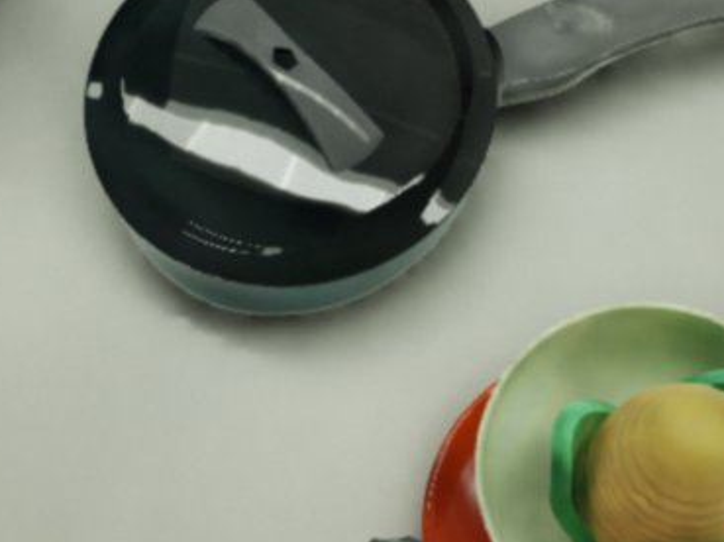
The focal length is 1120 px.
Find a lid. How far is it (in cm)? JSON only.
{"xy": [340, 36], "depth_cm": 30.5}
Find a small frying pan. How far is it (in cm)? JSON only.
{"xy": [522, 44], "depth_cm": 32.0}
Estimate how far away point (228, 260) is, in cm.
29.2
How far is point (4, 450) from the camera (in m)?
0.311
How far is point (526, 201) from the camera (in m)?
0.328
